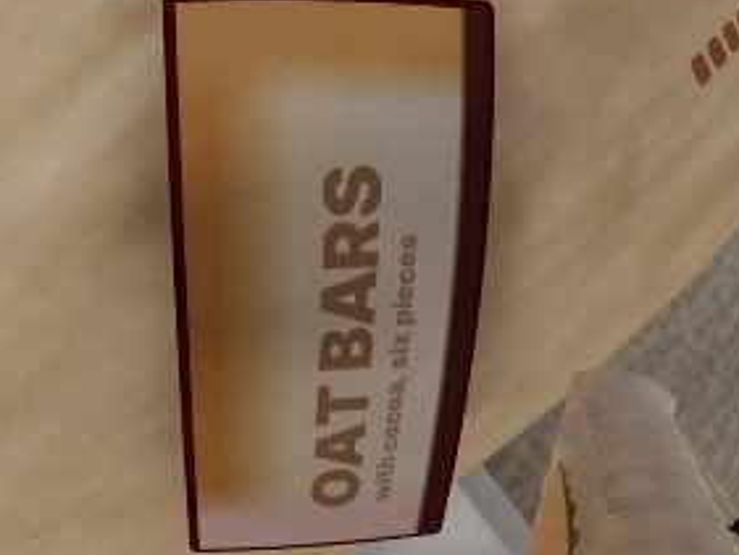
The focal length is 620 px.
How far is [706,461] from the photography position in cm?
91.3

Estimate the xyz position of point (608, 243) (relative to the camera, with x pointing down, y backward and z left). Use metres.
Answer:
(-0.010, -0.178, -0.073)

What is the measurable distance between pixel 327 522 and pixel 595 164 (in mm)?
119

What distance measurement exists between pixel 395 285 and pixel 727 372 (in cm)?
94.1

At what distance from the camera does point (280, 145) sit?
103mm

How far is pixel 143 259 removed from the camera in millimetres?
144

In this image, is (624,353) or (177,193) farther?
(624,353)

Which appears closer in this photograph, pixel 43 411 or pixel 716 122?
pixel 43 411

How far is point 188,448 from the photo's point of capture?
0.117 metres

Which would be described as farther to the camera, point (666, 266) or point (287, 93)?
point (666, 266)

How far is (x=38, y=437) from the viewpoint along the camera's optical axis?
0.152 meters

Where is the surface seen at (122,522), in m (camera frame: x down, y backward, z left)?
(0.076, -0.167, 0.072)

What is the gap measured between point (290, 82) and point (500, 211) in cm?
8.2

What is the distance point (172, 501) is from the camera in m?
0.169

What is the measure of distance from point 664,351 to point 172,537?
2.587 feet

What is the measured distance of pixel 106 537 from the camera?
16.8cm

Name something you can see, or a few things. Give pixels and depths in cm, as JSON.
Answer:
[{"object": "small box", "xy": [353, 443], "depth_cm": 12.6}]

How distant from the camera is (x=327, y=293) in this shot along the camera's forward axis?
0.114 m
